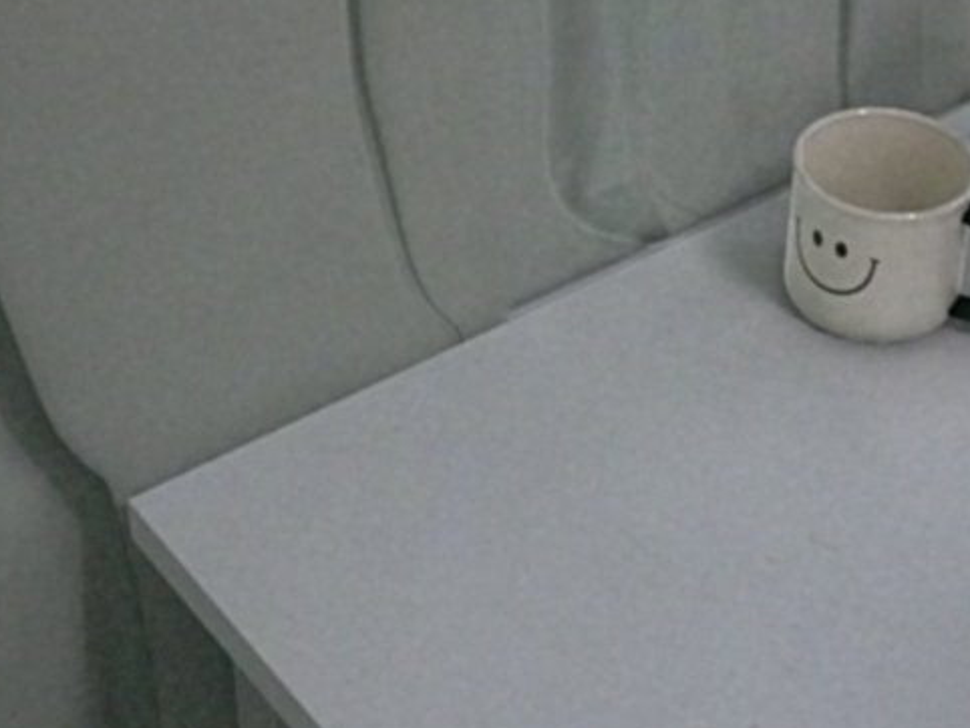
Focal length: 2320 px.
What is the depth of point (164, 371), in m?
1.048
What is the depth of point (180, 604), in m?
1.130
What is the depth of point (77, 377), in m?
1.018
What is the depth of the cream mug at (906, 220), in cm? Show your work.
Physical size ≈ 11.7 cm
Endpoints: (906, 111), (906, 337)
Apparent size = 337 - 111 = 226 px
Depth = focal length · physical size / apparent size = 2320 · 11.7 / 226 = 120.1 cm
